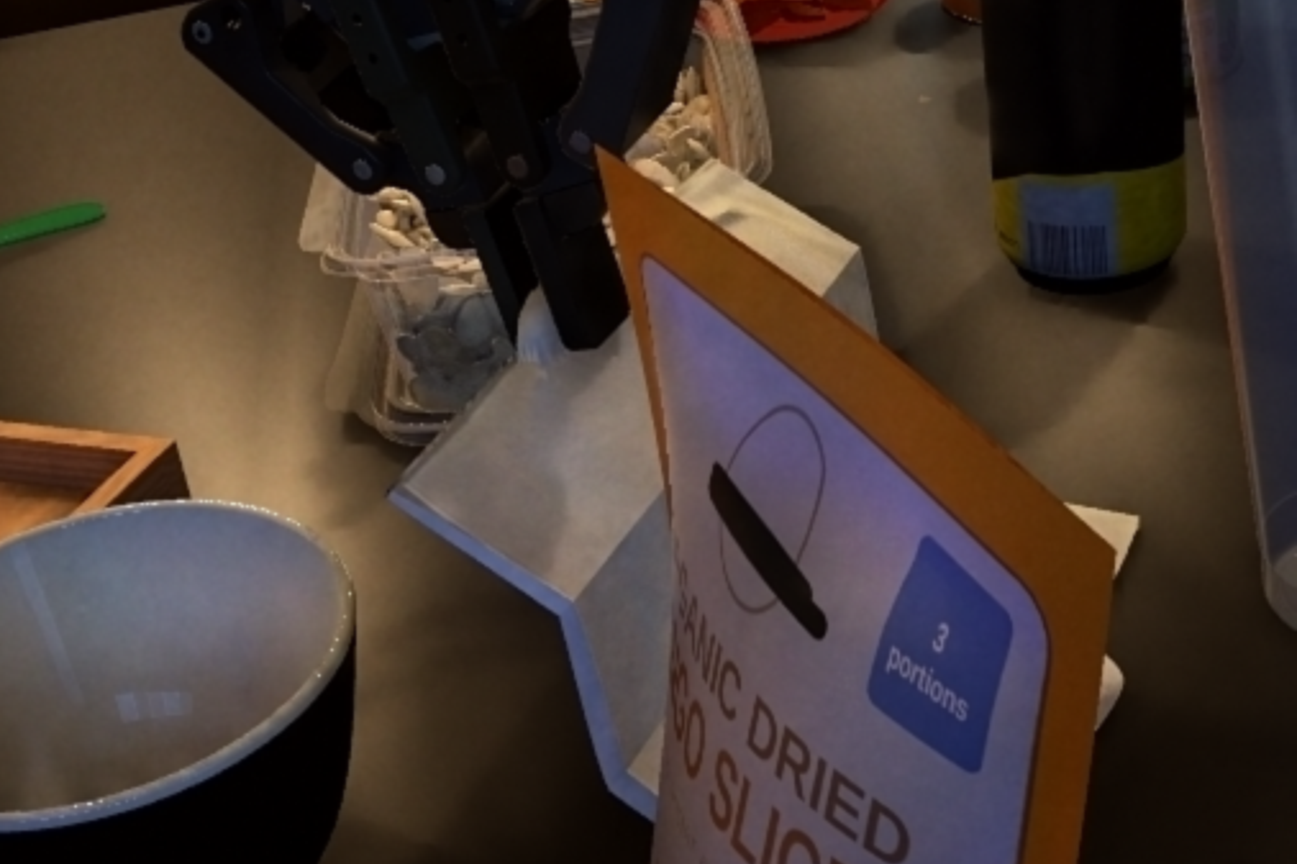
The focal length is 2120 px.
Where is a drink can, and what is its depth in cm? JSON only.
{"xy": [1049, 119], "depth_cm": 62.9}
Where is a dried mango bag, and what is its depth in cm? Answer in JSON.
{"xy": [842, 770], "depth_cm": 26.4}
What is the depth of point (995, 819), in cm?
24.2
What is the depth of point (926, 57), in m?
0.856
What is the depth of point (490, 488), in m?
0.438
